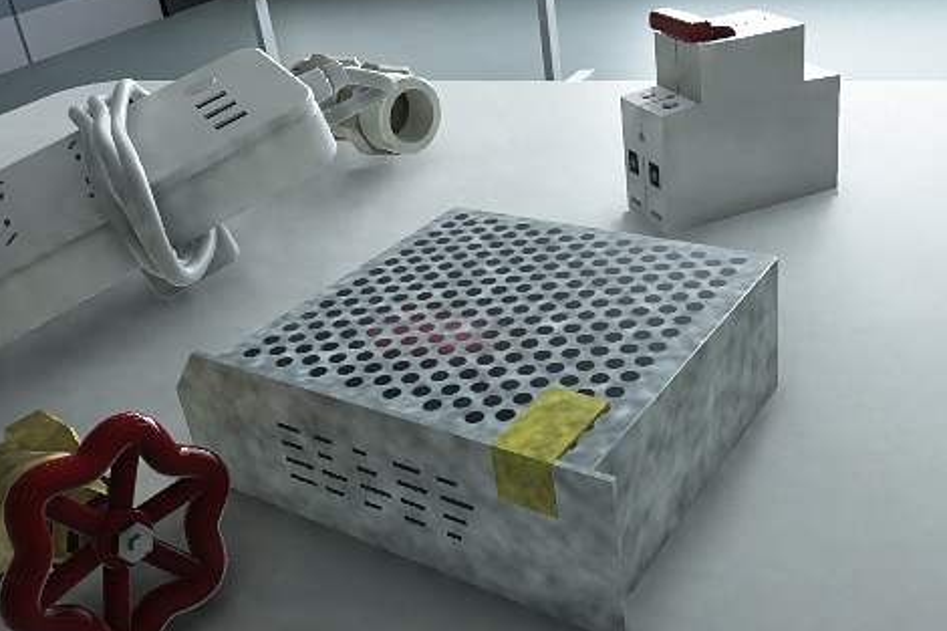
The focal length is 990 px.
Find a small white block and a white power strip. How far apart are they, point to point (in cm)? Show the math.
Small white block: at (746, 132), depth ≈ 36.6 cm
White power strip: at (87, 186), depth ≈ 33.4 cm
Difference in the image plane ≈ 23.0 cm
Depth difference = 36.6 − 33.4 = 3.2 cm
Total distance = √(difference in the image plane² + depth difference²) = √(23.0² + 3.2²) = 23.2 cm
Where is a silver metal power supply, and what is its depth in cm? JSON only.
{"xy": [460, 353], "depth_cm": 23.0}
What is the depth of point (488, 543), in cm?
20.9
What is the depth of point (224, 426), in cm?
24.9
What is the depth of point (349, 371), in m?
0.228
